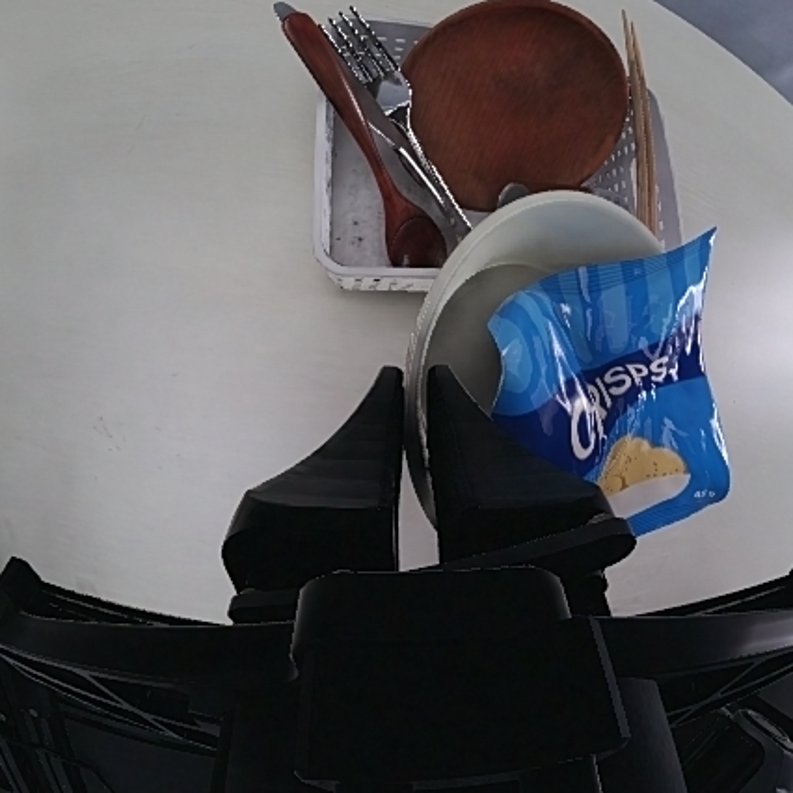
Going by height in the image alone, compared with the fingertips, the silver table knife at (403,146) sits higher.
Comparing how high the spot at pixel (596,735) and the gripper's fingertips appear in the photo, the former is lower.
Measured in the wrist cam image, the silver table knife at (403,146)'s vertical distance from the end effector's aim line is 0.063 m up.
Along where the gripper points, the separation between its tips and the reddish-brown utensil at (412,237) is 0.169 m.
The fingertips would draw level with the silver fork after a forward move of 0.146 m.
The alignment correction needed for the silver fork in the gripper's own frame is 0.007 m to the left and 0.091 m up.
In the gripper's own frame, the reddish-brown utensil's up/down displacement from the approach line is 0.005 m up.
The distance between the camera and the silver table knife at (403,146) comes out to 0.213 m.
